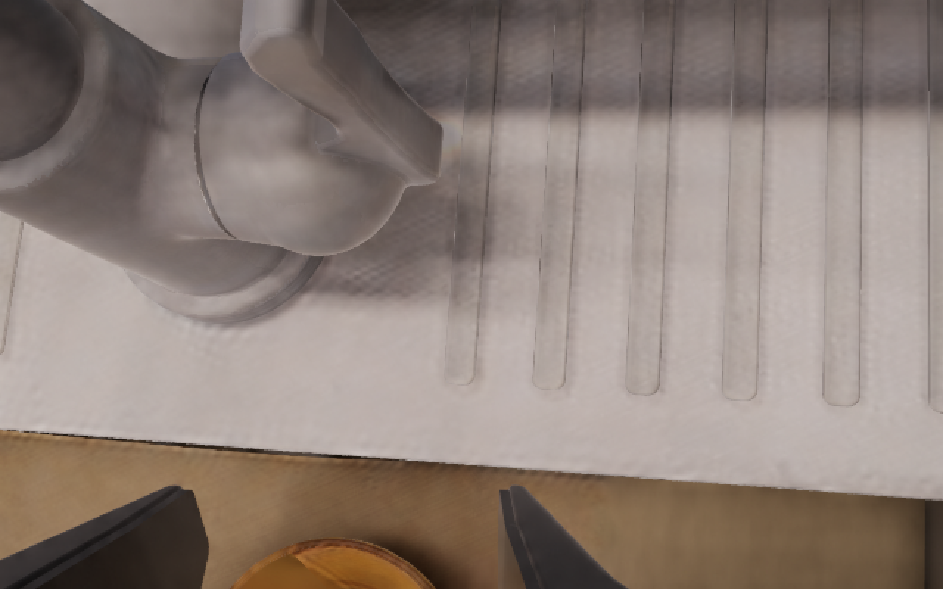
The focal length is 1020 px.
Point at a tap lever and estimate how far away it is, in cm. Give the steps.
Position in the image: (301, 108)
Edge pixels: (230, 54), (378, 230)
Size in the image = sqrt((378 - 230)^2 + (230 - 54)^2) = 230 px
True size ≈ 3.7 cm
Depth = focal length * true size / size in the image = 1020 * 3.7 / 230 = 16.4 cm
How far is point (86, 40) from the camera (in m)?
0.151
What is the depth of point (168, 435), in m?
0.218
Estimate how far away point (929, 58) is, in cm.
19.6
